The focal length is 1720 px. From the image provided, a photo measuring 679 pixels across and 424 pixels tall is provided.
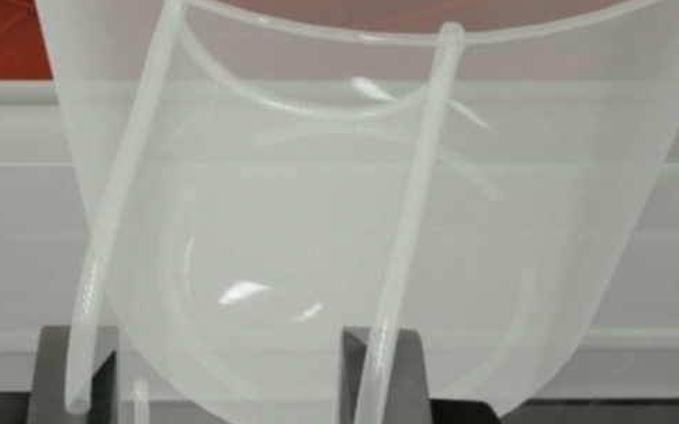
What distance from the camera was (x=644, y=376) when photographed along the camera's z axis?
0.974ft

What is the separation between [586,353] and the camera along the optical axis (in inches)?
11.42

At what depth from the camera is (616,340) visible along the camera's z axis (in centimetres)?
28.8

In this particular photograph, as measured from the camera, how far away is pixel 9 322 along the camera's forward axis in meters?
0.271

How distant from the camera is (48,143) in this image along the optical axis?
0.808ft
